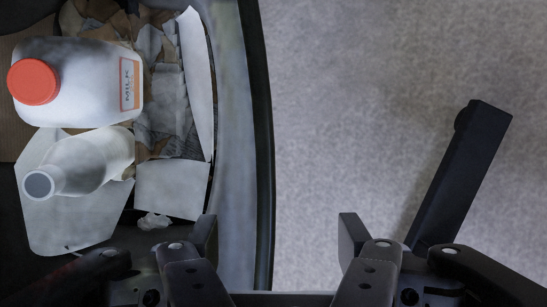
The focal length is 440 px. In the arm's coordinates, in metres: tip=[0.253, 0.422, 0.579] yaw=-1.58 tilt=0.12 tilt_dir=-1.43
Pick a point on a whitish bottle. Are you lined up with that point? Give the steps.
Whitish bottle: pixel (90, 159)
Spot straight below the gripper: (234, 128)
Error right in the picture ~ -0.155 m
Error up in the picture ~ -0.006 m
Picture right, in the arm's axes = (cos(yaw), sin(yaw)) = (cos(-1.58), sin(-1.58)) = (-0.009, -1.000)
Picture up, in the arm's axes = (-sin(yaw), cos(yaw)) = (1.000, -0.009)
Move = error right * picture right + error up * picture up = -0.155 * (-0.009, -1.000) + (-0.006) * (1.000, -0.009) = (-0.005, 0.155) m
New position = tip + move = (0.253, 0.422) + (-0.005, 0.155) = (0.248, 0.577) m
Distance to move = sqrt((-0.005)**2 + 0.155**2) = 0.155 m
Lined up (within 0.02 m)? 0.155 >= 0.02, so no
